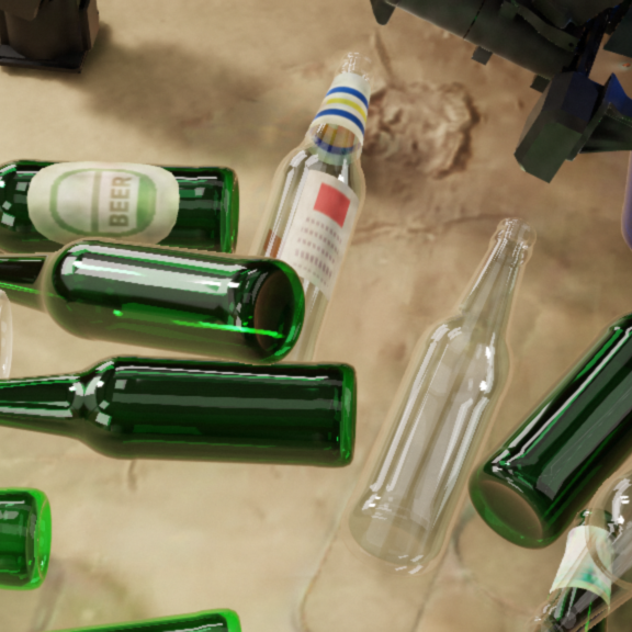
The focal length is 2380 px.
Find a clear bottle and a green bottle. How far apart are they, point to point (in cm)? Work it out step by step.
Clear bottle: pixel (459, 372), depth ~ 144.9 cm
Green bottle: pixel (266, 294), depth ~ 142.7 cm
Gap across the image ~ 12.7 cm
Depth gap = 144.9 - 142.7 = 2.2 cm
Total distance = sqrt(gap across the image**2 + depth gap**2) = sqrt(12.7**2 + 2.2**2) = 12.9 cm
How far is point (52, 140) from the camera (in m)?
1.680
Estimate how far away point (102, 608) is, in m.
1.423
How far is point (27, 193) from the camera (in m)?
1.560
